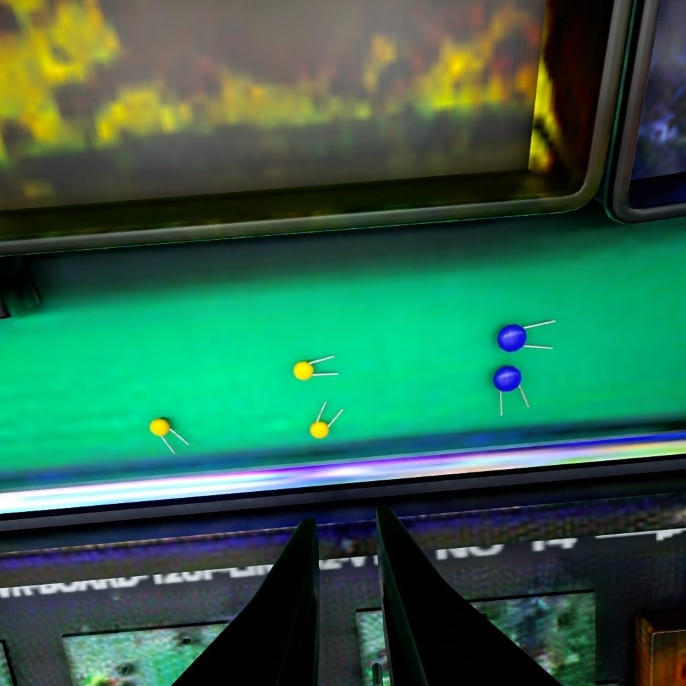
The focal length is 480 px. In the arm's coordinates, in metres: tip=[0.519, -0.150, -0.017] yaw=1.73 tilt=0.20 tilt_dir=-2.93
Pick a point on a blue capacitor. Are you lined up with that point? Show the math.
Blue capacitor: pixel (502, 375)
Where the gripper would land: (346, 490)
Offset right in the image ≈ 0.039 m
Offset up in the image ≈ 0.032 m
Image right, in the arm's axes = (cos(yaw), sin(yaw)) = (cos(1.73), sin(1.73)) = (-0.159, 0.987)
Image up, in the arm's axes = (-sin(yaw), cos(yaw)) = (-0.987, -0.159)
Move = offset right × image right + offset up × image up = 0.039 × (-0.159, 0.987) + 0.032 × (-0.987, -0.159) = (-0.038, 0.033) m
New position = tip + move = (0.519, -0.150) + (-0.038, 0.033) = (0.481, -0.117) m
Distance to move = √((-0.038)² + 0.033²) = 0.050 m
Lined up (within 0.02 m)? 0.050 ≥ 0.02, so no
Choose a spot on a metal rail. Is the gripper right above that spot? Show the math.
Metal rail: pixel (611, 443)
Where the gripper would land: (346, 490)
Offset right in the image ≈ 0.070 m
Offset up in the image ≈ 0.011 m
Image right, in the arm's axes = (cos(yaw), sin(yaw)) = (cos(1.73), sin(1.73)) = (-0.159, 0.987)
Image up, in the arm's axes = (-sin(yaw), cos(yaw)) = (-0.987, -0.159)
Move = offset right × image right + offset up × image up = 0.070 × (-0.159, 0.987) + 0.011 × (-0.987, -0.159) = (-0.022, 0.067) m
New position = tip + move = (0.519, -0.150) + (-0.022, 0.067) = (0.497, -0.083) m
Distance to move = √((-0.022)² + 0.067²) = 0.071 m
Lined up (within 0.02 m)? 0.071 ≥ 0.02, so no
